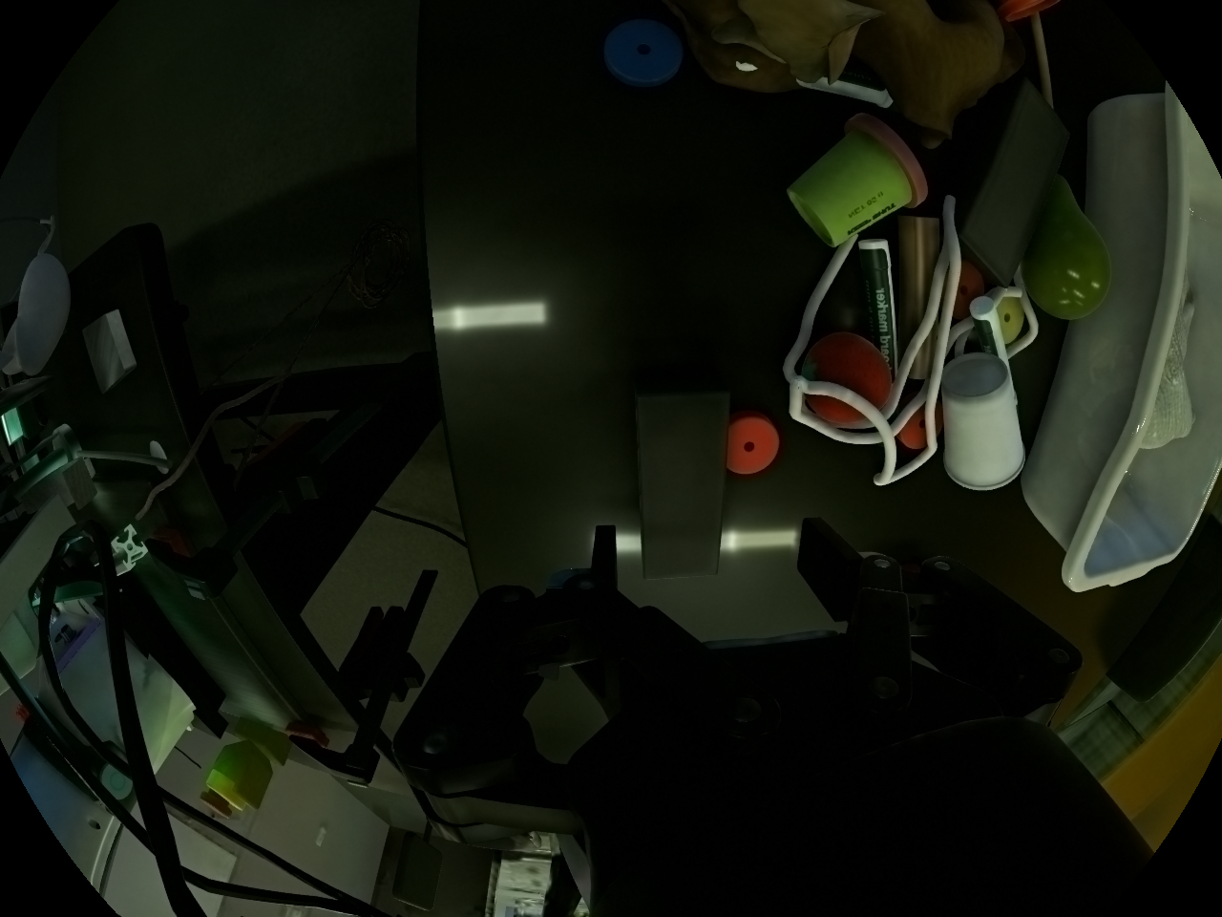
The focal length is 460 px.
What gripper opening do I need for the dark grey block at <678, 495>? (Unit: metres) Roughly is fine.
I'd estimate 0.05 metres.

